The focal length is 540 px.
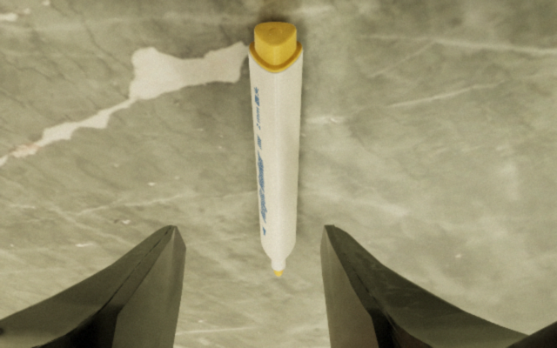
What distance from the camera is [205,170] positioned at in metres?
0.175

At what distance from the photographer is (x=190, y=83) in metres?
0.147

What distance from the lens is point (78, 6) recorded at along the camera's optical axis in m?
0.130

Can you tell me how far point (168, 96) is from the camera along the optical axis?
15.1 cm

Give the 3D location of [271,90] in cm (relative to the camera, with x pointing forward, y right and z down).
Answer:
(13.1, -0.2, -2.1)

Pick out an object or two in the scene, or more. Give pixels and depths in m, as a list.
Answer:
- white pen (280, 89): 0.131 m

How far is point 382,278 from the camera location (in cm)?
10.1

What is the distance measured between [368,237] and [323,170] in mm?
43

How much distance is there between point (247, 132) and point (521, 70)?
7.8 centimetres

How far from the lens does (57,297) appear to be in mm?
90

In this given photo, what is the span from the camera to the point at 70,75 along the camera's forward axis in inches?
5.73

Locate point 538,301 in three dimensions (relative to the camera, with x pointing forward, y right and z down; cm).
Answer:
(24.0, 11.7, 5.7)

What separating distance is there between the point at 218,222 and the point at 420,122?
0.082 meters

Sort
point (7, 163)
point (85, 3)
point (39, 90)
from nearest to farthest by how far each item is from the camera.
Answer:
1. point (85, 3)
2. point (39, 90)
3. point (7, 163)

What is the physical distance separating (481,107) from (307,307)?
0.131 meters

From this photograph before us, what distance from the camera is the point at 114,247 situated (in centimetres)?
21.0

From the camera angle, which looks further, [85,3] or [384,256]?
[384,256]

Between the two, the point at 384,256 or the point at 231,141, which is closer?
the point at 231,141
